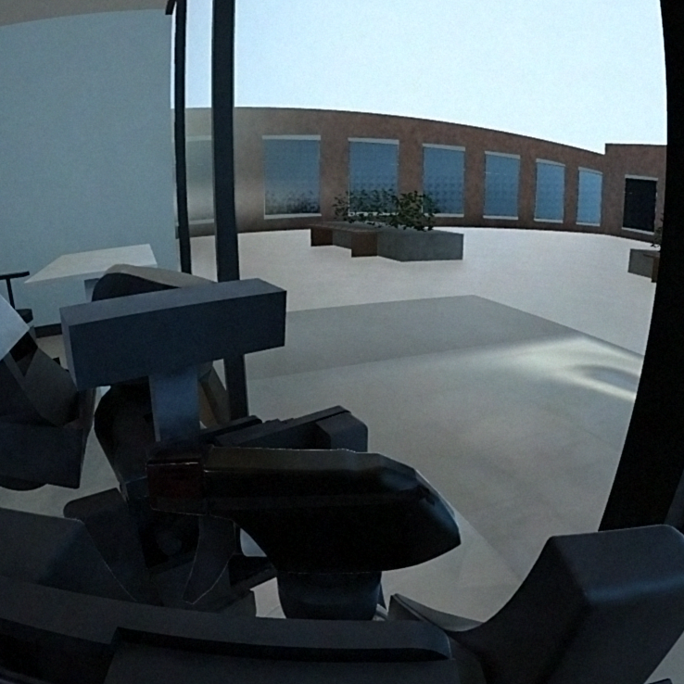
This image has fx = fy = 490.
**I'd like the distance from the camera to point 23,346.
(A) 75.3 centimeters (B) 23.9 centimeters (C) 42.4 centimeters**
B

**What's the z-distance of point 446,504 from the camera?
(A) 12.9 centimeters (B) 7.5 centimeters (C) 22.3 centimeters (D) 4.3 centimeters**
A

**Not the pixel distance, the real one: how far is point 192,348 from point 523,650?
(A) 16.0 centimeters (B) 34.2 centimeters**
A

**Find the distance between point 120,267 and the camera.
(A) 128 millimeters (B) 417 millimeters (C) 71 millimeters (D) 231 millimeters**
D

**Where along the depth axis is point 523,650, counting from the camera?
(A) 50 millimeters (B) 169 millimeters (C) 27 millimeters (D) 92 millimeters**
A

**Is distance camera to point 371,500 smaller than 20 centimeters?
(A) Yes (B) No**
A

